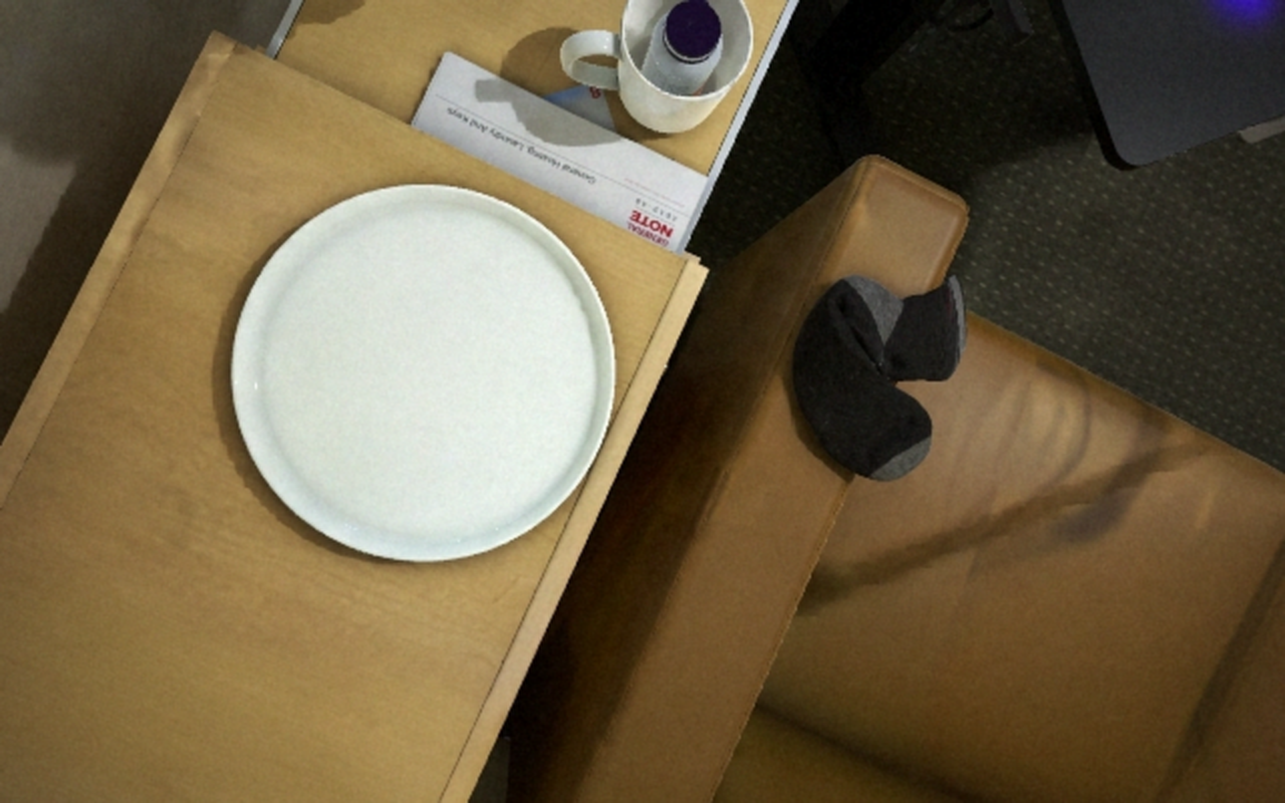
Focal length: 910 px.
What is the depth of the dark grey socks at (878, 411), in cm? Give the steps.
Physical span ≈ 15.4 cm
Edges: (878, 283), (878, 481)
Span in the image = 481 - 283 = 198 px
Depth = focal length · physical span / span in the image = 910 · 15.4 / 198 = 70.8 cm
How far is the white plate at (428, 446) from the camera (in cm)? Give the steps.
Physical span ≈ 26.4 cm
Edges: (231, 373), (613, 373)
Span in the image = 613 - 231 = 382 px
Depth = focal length · physical span / span in the image = 910 · 26.4 / 382 = 62.9 cm
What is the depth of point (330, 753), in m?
0.640
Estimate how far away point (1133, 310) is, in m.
1.519
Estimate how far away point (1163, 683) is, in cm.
102.3
